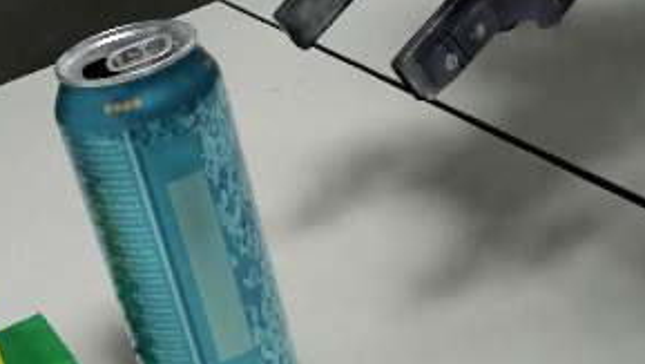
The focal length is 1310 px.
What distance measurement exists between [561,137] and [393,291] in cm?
15.9

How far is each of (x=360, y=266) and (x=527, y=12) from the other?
0.193 meters

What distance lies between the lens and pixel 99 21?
6.640 ft

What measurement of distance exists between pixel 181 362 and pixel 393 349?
0.107 m

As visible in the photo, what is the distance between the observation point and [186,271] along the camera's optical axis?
0.488 m

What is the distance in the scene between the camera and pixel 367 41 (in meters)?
0.900

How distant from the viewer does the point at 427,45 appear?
48.9cm

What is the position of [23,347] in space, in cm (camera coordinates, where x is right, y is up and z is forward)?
(-12.5, -6.9, 53.9)

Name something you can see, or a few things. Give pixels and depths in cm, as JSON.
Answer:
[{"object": "blue can", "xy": [141, 83], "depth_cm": 46.0}]

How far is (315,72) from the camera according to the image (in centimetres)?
87.1

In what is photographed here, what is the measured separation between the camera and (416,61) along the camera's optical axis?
487mm

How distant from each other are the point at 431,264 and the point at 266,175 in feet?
0.511

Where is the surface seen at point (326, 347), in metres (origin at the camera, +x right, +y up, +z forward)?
(0.002, -0.074, 0.582)

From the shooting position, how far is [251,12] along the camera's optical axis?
1007 millimetres

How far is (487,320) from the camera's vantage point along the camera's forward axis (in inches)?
22.64
